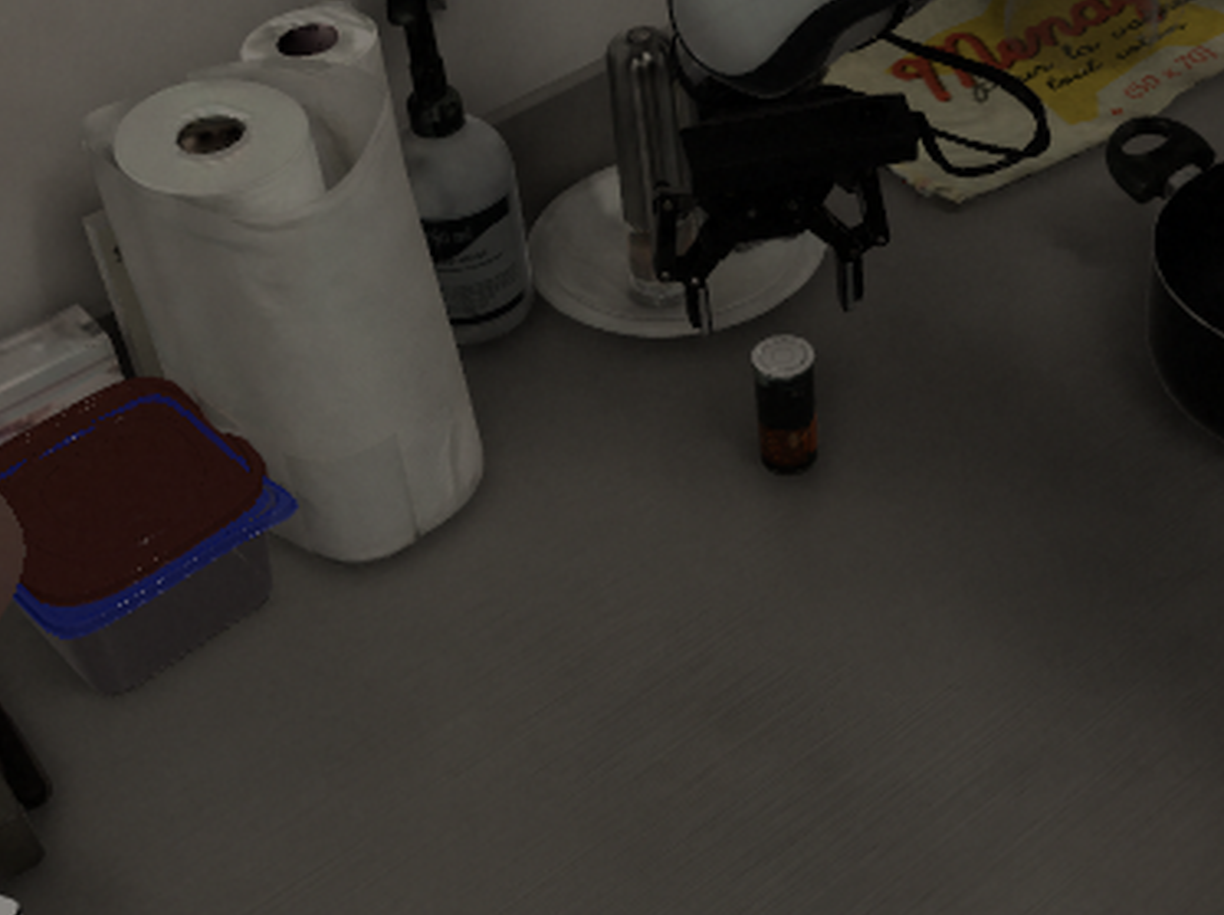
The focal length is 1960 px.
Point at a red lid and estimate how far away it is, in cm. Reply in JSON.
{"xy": [67, 500], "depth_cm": 121.2}
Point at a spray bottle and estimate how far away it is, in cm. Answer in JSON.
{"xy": [480, 254], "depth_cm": 138.4}
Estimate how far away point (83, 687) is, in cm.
121.2
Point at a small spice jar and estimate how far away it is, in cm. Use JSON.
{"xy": [795, 427], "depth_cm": 127.7}
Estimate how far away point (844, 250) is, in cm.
121.5
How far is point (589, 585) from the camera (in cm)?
124.6
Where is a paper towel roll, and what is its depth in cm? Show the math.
Pixel: (326, 300)
Opposite edges: (216, 65), (388, 553)
Span in pixels = √((388 - 216)² + (553 - 65)²) = 517 px
Real span ≈ 32.5 cm
Depth = focal length × real span / span in pixels = 1960 × 32.5 / 517 = 123.2 cm
